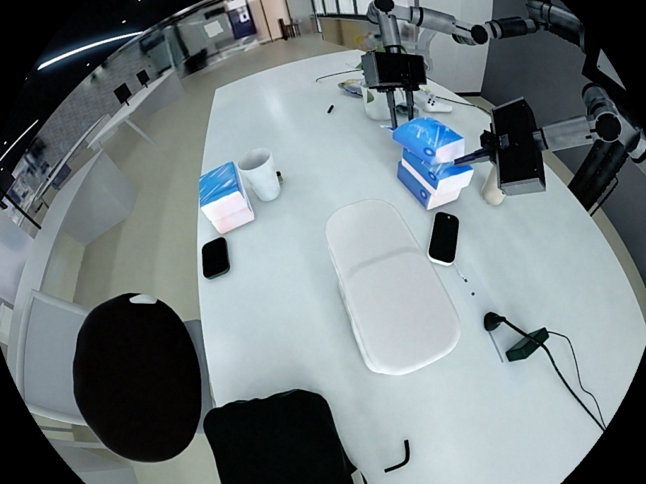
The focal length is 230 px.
**I'd like the distance from the camera to the surface at x=402, y=429.**
11.3 inches

**I'd like the distance from the camera to the tissue pack at x=422, y=133.**
16.0 inches

**I'd like the distance from the camera to the black rounded slab at x=445, y=233.**
17.8 inches

**I'd like the distance from the camera to the white drink cup at x=264, y=181.**
21.0 inches

